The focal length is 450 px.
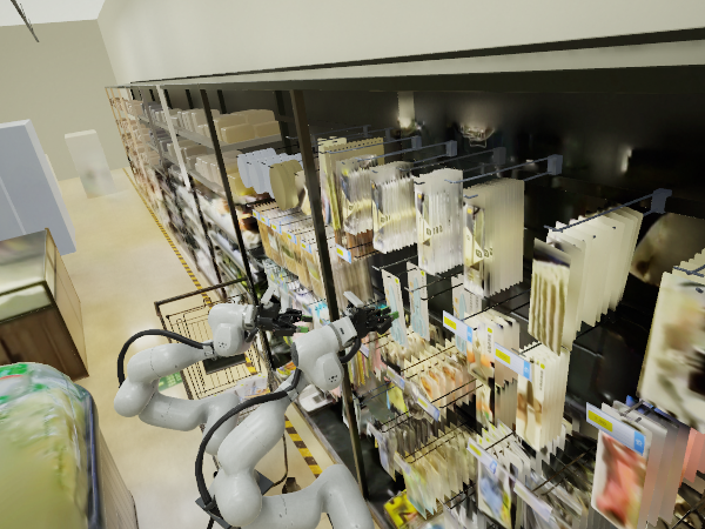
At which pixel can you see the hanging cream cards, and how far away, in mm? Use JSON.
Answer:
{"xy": [556, 314], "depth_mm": 808}

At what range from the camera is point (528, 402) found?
1040mm

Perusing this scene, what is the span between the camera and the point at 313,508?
1.26 metres

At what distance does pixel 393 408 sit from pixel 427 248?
1241mm

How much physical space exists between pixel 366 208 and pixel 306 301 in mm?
873

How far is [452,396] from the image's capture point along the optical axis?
157.0 cm

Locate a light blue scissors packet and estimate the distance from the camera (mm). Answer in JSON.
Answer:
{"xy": [396, 334], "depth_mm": 1497}

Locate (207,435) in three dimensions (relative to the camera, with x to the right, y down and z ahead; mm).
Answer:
(-397, 468, 1248)

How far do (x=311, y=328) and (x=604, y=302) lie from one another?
1560mm

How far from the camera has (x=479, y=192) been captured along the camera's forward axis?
39.83 inches

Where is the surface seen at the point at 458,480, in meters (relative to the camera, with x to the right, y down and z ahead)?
(0.428, 0.866, 1.823)

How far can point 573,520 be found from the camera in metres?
1.08

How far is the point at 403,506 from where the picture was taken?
2.01 metres

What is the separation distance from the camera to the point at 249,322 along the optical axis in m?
1.48

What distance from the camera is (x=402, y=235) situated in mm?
1396

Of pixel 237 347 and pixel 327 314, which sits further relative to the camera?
pixel 327 314

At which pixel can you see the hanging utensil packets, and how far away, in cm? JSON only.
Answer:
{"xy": [496, 241], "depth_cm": 105.1}

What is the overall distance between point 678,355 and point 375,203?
845 mm

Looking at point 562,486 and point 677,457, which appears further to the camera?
point 562,486

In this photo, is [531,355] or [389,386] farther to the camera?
[389,386]
